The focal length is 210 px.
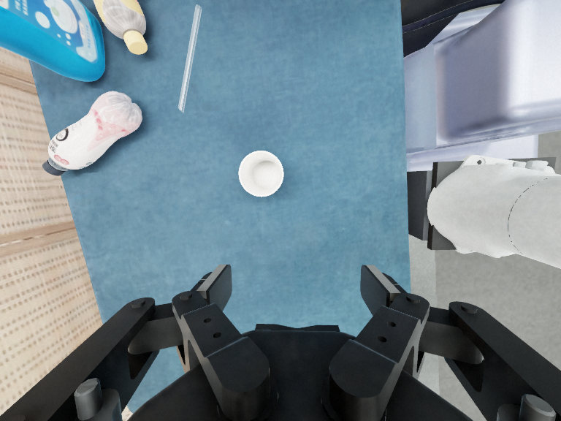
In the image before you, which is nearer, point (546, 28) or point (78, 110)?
point (546, 28)

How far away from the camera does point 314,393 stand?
0.05 meters

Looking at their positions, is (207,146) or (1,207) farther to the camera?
(1,207)

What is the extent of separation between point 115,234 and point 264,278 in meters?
0.34

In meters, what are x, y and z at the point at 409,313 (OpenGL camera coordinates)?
(0.050, -0.040, -0.082)

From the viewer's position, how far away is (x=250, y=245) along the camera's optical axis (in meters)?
0.45

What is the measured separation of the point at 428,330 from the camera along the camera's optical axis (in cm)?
8.6

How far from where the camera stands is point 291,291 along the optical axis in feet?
1.52

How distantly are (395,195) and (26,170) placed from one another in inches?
42.73

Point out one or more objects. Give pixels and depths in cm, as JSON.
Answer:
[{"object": "clear straw", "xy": [195, 25], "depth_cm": 38.3}, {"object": "white paper cup", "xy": [269, 177], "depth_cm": 42.1}]

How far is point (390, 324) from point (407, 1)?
0.67m

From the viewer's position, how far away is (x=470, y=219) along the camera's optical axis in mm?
330

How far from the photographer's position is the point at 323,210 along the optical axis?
431 mm

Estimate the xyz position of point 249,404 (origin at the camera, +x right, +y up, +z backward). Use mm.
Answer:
(-7, -42, -46)

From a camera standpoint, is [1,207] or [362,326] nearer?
[362,326]

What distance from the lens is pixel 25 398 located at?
5.2cm

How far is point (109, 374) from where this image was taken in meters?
0.07

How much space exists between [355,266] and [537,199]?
0.908 ft
